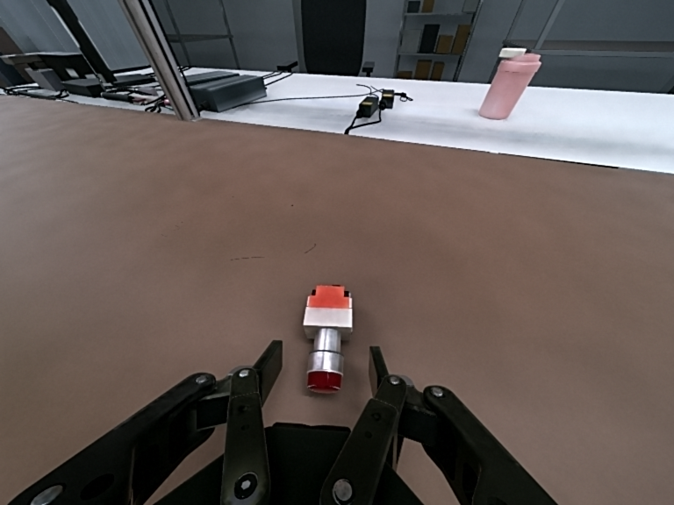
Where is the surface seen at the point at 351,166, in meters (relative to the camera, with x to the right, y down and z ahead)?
(0.028, -0.166, 0.401)

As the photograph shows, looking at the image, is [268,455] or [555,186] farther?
[555,186]

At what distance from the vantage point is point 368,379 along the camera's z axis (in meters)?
0.166

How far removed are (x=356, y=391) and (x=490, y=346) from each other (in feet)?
0.400

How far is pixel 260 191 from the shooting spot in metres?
0.345

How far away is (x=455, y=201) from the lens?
0.322 meters

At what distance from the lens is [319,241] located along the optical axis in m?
0.267

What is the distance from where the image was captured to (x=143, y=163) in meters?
0.415

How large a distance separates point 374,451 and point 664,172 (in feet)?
2.295

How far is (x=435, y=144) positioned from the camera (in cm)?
47.3

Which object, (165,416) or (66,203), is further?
(66,203)

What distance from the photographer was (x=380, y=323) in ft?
0.642

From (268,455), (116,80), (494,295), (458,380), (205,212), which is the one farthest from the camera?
(116,80)

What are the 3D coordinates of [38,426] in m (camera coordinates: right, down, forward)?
(-0.211, 0.123, 0.148)

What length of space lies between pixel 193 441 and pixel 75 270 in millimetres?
284

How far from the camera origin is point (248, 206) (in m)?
0.319

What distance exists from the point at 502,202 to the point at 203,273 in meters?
0.423
